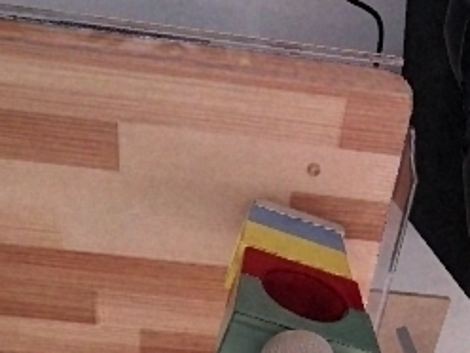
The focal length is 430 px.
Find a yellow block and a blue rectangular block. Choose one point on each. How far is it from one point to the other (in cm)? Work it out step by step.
Yellow block: at (283, 245), depth ≈ 22.4 cm
Blue rectangular block: at (298, 226), depth ≈ 25.8 cm
Difference in the image plane ≈ 1.3 cm
Depth difference = 25.8 - 22.4 = 3.4 cm
Straight-line distance = √(difference in the image plane² + depth difference²) = √(1.3² + 3.4²) = 3.6 cm
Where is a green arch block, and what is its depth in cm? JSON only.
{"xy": [357, 346], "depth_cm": 16.6}
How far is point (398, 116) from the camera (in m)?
0.259
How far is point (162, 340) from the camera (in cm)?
32.5
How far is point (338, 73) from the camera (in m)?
0.249
